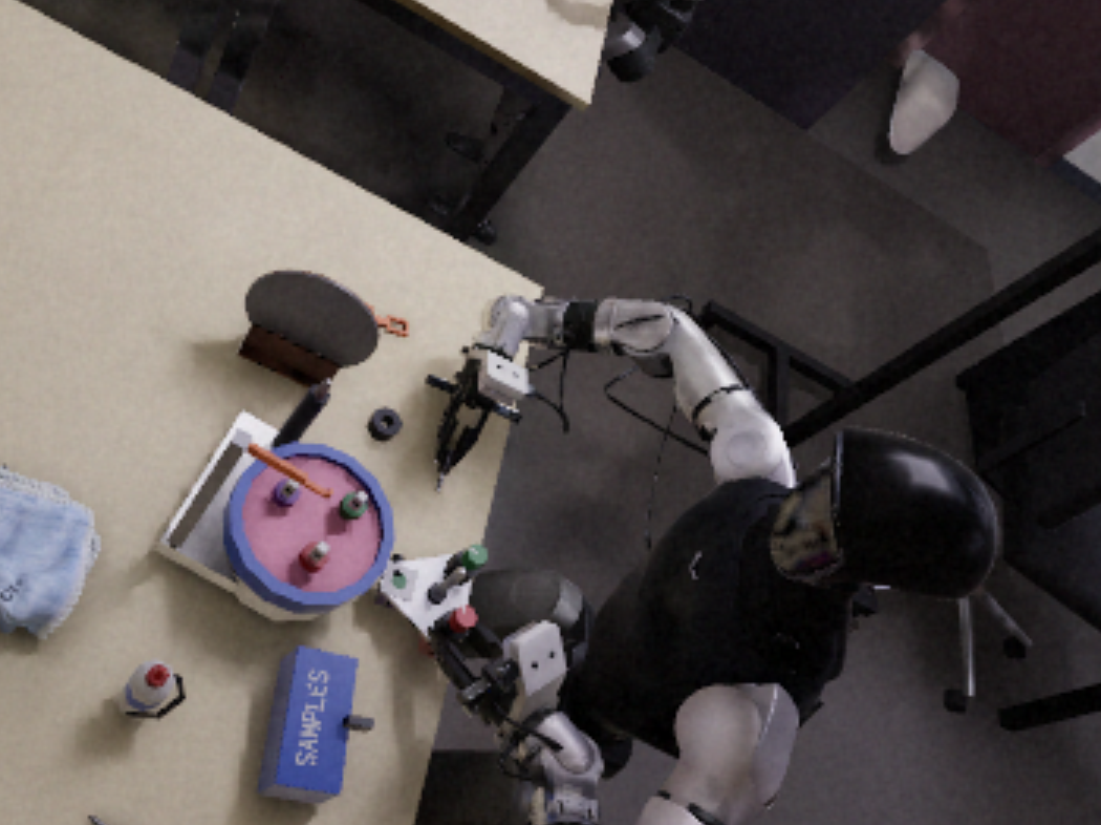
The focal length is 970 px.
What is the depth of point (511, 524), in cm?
206.5
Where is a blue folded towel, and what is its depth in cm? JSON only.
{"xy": [1, 558], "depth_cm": 80.5}
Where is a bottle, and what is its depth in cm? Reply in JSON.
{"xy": [162, 675], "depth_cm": 76.7}
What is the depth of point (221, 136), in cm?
120.1
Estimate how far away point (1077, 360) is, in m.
2.142
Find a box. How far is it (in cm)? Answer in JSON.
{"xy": [309, 700], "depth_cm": 85.0}
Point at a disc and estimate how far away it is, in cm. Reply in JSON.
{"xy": [347, 332], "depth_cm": 102.3}
